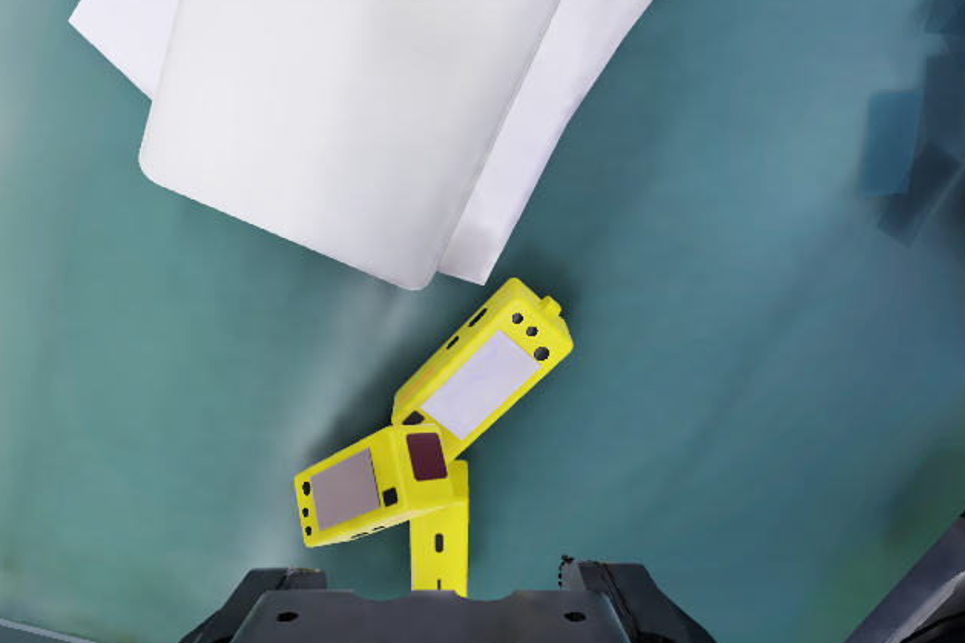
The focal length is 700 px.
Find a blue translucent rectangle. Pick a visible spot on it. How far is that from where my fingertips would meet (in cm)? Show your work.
Where the fingertips would meet: pixel (447, 578), depth ≈ 14.9 cm
Blue translucent rectangle: pixel (889, 169), depth ≈ 21.3 cm
Ahead = object depth − fingertip depth = 21.3 − 14.9 = 6.4 cm
Right of the fingertips ≈ 13.3 cm
Down from the fingertips ≈ -10.4 cm
Distance = √(ahead² + right² + down²) = √(6.4² + 13.3² + (-10.4)²) = 18.1 cm
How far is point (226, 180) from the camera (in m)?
0.15
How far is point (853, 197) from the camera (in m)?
0.22
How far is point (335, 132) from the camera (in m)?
0.15
